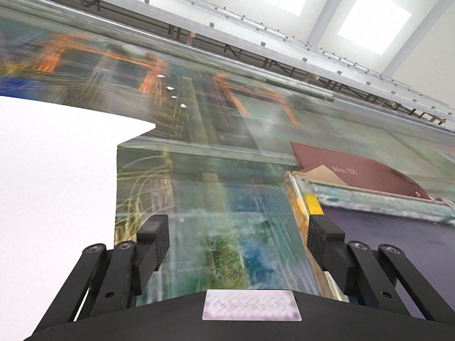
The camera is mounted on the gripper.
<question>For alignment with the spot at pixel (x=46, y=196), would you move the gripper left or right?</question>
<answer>left</answer>
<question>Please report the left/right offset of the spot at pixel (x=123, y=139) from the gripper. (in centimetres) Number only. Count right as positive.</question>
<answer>-19.1</answer>
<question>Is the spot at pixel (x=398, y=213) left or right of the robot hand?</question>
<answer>right</answer>
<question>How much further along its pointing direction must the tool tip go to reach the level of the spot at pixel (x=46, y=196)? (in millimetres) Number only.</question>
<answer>139</answer>
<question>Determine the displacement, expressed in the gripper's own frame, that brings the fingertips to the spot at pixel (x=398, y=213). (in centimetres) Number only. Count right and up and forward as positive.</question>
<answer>(32.4, -11.2, 26.9)</answer>
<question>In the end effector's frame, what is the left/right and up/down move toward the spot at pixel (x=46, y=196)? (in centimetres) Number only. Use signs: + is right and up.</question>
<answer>(-22.3, -3.1)</answer>
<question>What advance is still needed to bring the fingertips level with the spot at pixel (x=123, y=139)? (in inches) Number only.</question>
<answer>10.7</answer>
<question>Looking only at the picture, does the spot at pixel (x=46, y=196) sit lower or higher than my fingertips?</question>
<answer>higher</answer>
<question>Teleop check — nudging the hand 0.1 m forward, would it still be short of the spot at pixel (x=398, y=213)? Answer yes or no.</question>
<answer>yes</answer>
